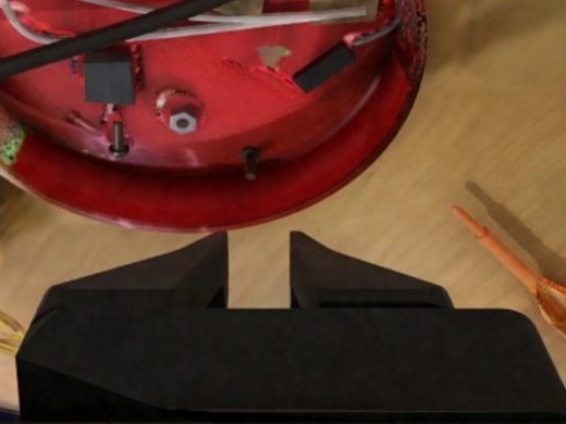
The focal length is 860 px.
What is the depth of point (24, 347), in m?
0.112
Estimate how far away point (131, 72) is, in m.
0.208
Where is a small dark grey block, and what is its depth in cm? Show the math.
Location: (317, 72)
Edge pixels: (298, 85), (350, 48)
Size in the image = √((350 - 298)² + (85 - 48)²) = 64 px
Actual size ≈ 1.6 cm
Depth = focal length × actual size / size in the image = 860 × 1.6 / 64 = 21.5 cm
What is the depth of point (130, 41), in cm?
20.7
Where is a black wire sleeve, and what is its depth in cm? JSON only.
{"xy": [53, 50], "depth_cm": 19.1}
